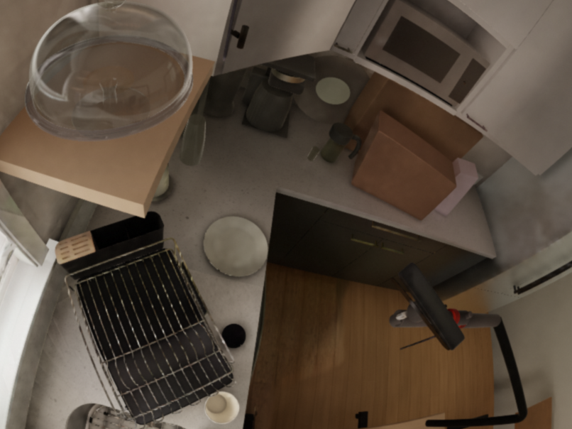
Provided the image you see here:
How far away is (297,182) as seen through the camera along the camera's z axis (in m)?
1.231

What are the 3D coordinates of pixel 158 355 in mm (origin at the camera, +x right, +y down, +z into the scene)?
(-329, 376, 660)

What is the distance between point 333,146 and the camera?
1.298 m

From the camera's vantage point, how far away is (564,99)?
2.937 feet

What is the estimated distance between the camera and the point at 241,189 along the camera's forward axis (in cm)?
110.9

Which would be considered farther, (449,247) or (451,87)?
(449,247)

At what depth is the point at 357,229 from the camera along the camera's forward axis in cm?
146.9

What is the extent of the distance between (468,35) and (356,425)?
93.60 inches

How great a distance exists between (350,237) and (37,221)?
1.394 meters

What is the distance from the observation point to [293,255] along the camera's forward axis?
1769 millimetres

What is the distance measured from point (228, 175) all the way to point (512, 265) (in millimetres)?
1754

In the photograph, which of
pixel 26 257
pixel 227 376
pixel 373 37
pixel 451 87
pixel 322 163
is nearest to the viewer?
pixel 26 257

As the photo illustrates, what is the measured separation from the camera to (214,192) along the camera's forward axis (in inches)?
41.66

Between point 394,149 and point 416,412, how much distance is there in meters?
2.006

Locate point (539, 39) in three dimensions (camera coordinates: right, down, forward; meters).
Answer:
(1.062, -0.696, 0.724)

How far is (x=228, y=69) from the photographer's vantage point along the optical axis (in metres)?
0.660

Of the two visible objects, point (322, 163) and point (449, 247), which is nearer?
point (322, 163)
